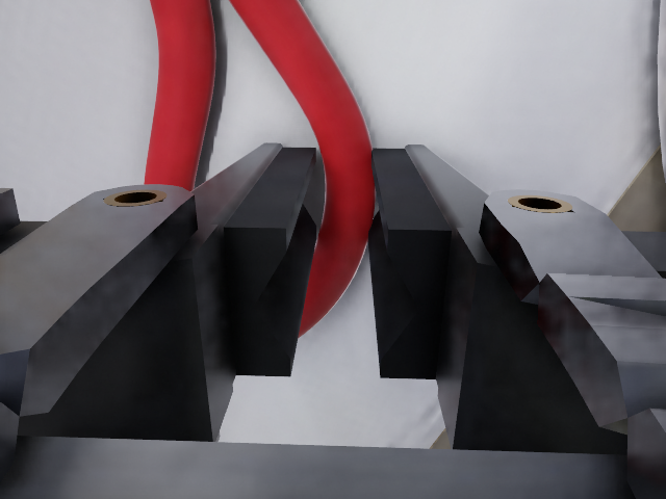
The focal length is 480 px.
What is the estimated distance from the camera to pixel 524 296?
0.036m

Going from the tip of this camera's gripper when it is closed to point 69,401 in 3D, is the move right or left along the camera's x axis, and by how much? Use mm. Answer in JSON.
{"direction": "left", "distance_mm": 31}

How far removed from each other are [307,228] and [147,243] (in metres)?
0.067

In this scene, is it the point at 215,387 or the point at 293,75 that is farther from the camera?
the point at 293,75

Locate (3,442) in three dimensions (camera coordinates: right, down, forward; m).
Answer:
(-0.015, 0.009, 0.021)

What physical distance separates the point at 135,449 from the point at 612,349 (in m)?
0.024

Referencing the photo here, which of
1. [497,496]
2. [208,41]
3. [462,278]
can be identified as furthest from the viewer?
[208,41]

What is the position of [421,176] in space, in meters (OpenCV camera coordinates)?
(0.015, -0.012, 0.081)

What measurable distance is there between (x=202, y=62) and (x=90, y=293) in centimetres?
7.9

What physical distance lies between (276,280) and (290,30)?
2.02 inches

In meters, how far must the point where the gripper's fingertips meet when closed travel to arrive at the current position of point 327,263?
0.016

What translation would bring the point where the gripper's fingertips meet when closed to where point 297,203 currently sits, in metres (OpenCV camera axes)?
(-0.007, 0.005, -0.040)

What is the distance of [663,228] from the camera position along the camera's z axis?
109mm

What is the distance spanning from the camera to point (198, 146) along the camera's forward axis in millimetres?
104

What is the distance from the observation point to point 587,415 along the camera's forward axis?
5.0cm

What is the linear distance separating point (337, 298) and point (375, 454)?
92mm

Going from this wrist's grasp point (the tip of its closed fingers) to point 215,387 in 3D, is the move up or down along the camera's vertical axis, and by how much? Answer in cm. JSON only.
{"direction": "down", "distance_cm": 2.8}

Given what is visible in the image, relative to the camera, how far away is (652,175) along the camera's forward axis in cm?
10.5

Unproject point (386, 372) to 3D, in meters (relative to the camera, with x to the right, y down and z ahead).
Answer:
(0.007, 0.017, 0.064)

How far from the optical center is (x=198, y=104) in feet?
0.326

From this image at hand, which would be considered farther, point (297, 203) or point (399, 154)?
point (399, 154)

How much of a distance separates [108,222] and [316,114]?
0.213ft

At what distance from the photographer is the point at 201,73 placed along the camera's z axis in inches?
3.82

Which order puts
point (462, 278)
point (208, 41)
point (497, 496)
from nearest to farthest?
point (497, 496) < point (462, 278) < point (208, 41)

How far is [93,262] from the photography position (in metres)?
0.033

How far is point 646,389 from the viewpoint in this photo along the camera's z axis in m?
0.022

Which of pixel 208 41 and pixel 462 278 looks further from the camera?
pixel 208 41
